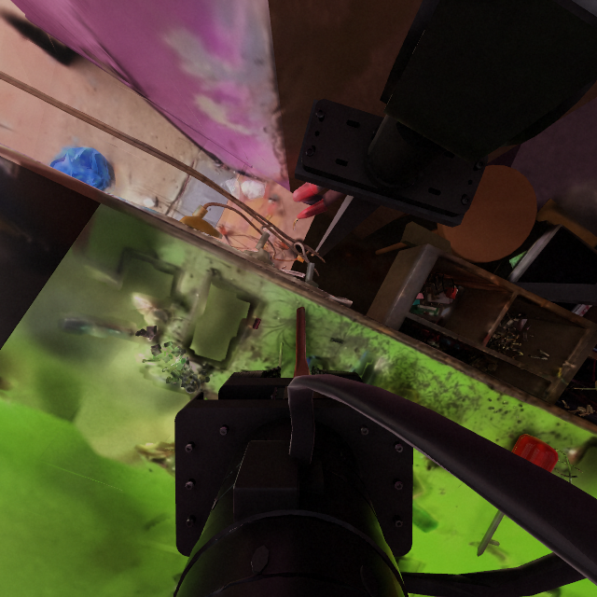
Operator: What's the distance to the paint brush at (299, 325) from the camera position in millimetres? Digits only.
Robot: 223
Operator: So how far away from us is the point at (471, 287) in this picture in millimetres? Digits only.
Robot: 399
Operator: Please report the distance between the lens and the point at (173, 263). Give it in millimetres. Digits only.
Robot: 226
Operator: the depth at the point at (400, 465) in millimetres? Digits only.
Robot: 75
Operator: Check: the point at (176, 239) nearer than 300 mm to camera? Answer yes or no.
Robot: yes
Operator: Of the two, the point at (438, 164) and the point at (439, 143), which one is farther back?
Robot: point at (438, 164)
Operator: distance the point at (438, 164) and the paint brush at (299, 325)
Give it in millimetres. Digits only.
Robot: 241
Operator: Find the depth of the point at (403, 251). Give it in millimetres. Digits only.
Robot: 393
